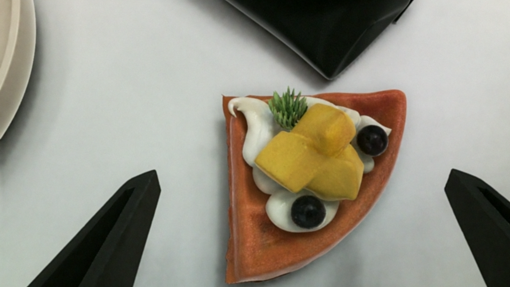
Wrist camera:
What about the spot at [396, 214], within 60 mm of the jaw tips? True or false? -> false
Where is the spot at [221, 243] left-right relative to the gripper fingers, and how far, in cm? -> 3.7 cm to the left
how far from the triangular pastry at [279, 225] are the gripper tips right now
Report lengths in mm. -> 33 mm
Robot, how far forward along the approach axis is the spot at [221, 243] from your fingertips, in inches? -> 1.3 in
